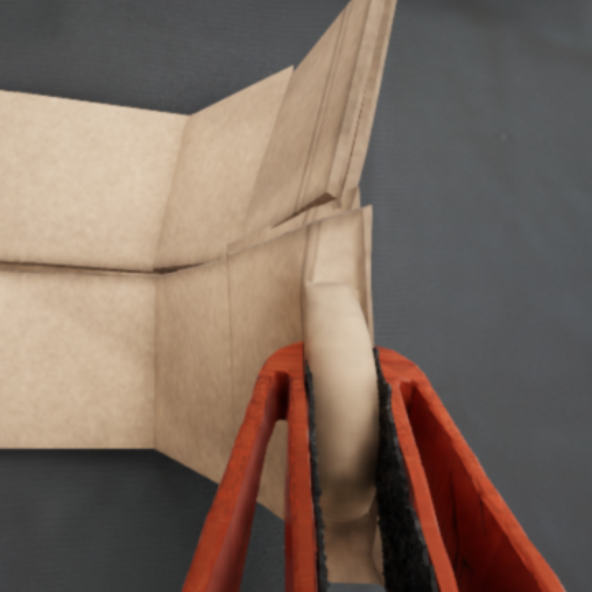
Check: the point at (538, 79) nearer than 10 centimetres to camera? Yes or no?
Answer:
No
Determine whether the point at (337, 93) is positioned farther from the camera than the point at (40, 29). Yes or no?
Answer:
No
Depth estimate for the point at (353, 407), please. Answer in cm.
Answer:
Roughly 8.4 centimetres
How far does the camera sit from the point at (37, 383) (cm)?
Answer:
Roughly 21.5 centimetres
